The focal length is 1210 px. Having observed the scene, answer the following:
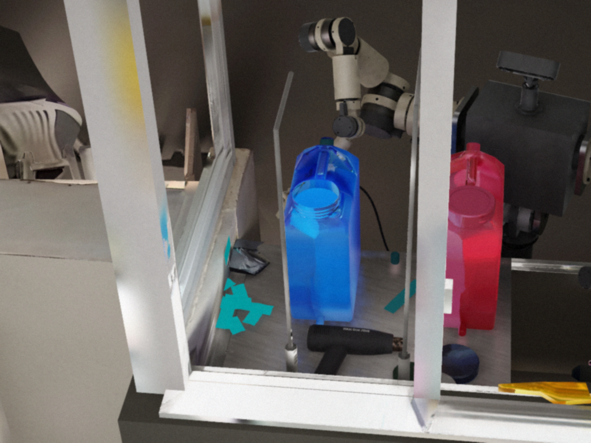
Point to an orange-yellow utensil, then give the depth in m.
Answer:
[560,389], 2.726 m

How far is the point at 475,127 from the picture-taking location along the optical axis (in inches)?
126.41

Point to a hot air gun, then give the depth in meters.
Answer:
(338, 342), 3.015 meters

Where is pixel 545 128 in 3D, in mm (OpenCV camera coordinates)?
(646, -239, 3125)

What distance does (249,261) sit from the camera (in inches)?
130.88

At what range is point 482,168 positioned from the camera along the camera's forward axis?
9.828 feet

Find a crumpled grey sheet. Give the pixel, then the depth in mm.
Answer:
(247, 255), 3343 mm

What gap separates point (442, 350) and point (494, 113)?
0.649 metres

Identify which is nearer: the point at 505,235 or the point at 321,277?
the point at 321,277

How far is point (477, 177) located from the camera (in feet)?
9.766

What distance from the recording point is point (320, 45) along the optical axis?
3206mm

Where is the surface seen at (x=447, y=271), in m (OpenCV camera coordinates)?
(0.366, 0.122, 2.928)

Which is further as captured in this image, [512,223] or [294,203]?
[512,223]

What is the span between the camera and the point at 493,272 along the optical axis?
2.907 meters

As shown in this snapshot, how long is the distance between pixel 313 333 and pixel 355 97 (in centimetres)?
63.3

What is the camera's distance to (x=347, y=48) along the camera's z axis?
318.1 cm

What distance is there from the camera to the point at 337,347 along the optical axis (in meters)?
3.009

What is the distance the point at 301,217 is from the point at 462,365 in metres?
0.544

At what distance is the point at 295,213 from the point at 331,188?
4.62 inches

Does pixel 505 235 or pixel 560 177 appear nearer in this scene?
pixel 560 177
